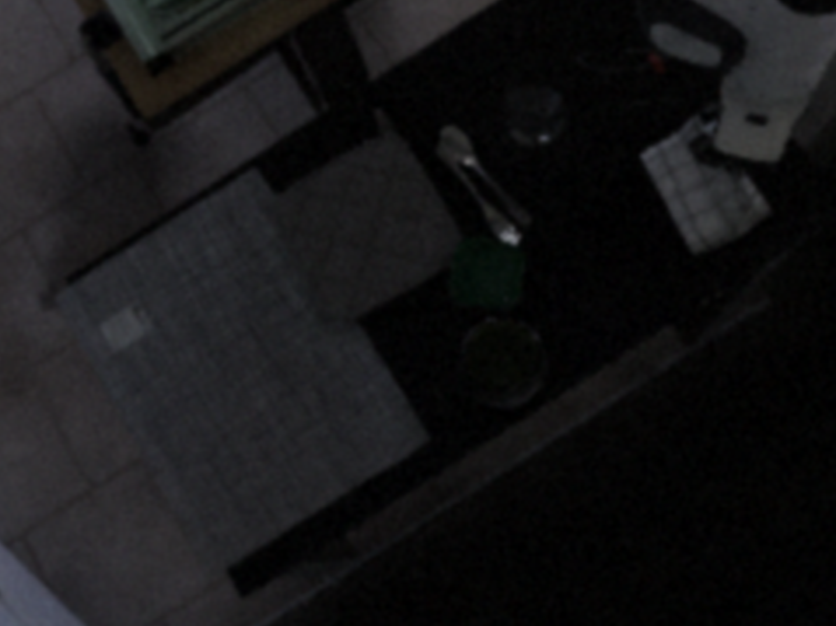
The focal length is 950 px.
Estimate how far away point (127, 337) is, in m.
1.278
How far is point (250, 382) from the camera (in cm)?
123.6
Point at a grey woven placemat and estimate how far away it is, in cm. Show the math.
Location: (218, 421)
Edge pixels: (147, 234), (320, 510)
Apparent span = sqrt((320 - 147)^2 + (510 - 234)^2) = 326 px
Actual span: about 44.6 cm
Distance from the camera = focal length * actual span / apparent span = 950 * 44.6 / 326 = 130.0 cm
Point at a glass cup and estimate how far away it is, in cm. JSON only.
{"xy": [536, 99], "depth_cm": 125.3}
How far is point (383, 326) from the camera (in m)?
1.228
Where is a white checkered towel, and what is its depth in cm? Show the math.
Location: (722, 215)
Edge pixels: (670, 136), (735, 237)
Apparent span = sqrt((735 - 670)^2 + (237 - 136)^2) = 120 px
Actual span: about 15.0 cm
Distance from the camera = focal length * actual span / apparent span = 950 * 15.0 / 120 = 118.8 cm
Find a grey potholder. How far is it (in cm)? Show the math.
Location: (348, 204)
Edge pixels: (293, 261), (428, 178)
Apparent span = sqrt((428 - 293)^2 + (261 - 178)^2) = 158 px
Actual span: about 20.9 cm
Distance from the camera = focal length * actual span / apparent span = 950 * 20.9 / 158 = 125.7 cm
